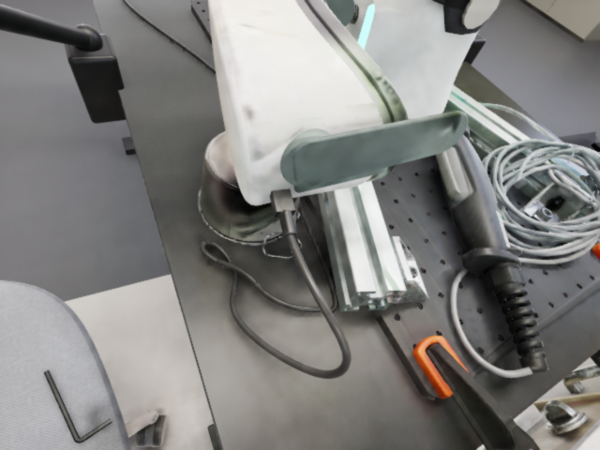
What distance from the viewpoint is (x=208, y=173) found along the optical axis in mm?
245

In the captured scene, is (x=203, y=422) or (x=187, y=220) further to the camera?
(x=203, y=422)

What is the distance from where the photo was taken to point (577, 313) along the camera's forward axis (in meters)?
0.311

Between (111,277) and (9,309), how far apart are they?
524 millimetres

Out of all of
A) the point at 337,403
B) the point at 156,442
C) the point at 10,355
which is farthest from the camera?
the point at 156,442

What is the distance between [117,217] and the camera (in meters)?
1.041

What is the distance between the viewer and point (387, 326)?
254mm

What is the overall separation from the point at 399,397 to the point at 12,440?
0.428m

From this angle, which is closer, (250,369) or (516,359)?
(250,369)

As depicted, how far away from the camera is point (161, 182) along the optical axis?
29.9 cm

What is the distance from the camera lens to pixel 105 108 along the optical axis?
1.207 feet

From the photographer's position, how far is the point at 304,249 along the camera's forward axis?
288mm

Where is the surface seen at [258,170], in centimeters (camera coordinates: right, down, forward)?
(-2.1, -2.8, 16.3)

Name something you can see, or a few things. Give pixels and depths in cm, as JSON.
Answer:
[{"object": "enabling switch", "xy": [471, 190], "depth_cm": 30.8}, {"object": "coiled grey cable", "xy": [588, 230], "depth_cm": 31.0}, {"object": "oven knob", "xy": [556, 419], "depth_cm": 45.7}]

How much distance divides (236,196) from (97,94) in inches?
9.45

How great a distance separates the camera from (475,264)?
27.7 cm

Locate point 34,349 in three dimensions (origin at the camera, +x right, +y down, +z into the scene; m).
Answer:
(-0.342, 0.160, 0.413)

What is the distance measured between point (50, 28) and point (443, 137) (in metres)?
0.313
